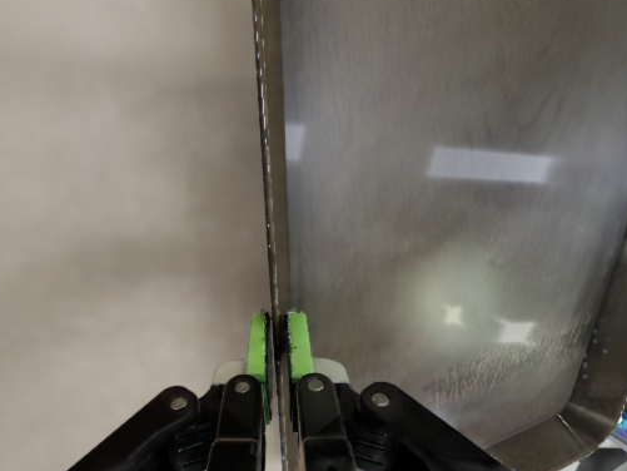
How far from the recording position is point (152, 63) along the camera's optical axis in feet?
0.57

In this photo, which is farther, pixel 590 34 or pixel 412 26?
pixel 590 34

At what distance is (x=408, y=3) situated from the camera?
150 mm

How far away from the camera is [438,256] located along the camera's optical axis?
0.21 m

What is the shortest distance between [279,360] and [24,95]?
16.9cm

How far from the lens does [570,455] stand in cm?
32.9

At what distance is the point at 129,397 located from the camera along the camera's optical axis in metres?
0.23

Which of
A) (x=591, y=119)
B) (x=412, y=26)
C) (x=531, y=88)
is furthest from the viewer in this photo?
(x=591, y=119)

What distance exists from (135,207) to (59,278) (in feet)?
0.19

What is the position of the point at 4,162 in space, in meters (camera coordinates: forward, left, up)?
(0.157, 0.152, 0.036)

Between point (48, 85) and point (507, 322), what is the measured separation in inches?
11.84

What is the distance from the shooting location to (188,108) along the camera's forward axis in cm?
19.1

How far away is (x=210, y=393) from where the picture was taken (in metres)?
0.12

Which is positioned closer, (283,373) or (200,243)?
(283,373)

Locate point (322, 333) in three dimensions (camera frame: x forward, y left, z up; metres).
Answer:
(0.191, -0.002, -0.050)

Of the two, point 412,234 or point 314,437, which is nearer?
point 314,437

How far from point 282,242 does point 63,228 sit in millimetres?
127

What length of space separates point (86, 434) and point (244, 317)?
13.0 cm

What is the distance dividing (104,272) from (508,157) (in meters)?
0.23

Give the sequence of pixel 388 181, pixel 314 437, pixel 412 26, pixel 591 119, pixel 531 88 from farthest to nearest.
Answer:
pixel 591 119
pixel 531 88
pixel 388 181
pixel 412 26
pixel 314 437

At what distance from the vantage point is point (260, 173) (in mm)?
224

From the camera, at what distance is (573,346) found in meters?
0.31

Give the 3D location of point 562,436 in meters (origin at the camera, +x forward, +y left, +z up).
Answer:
(0.336, -0.199, -0.164)
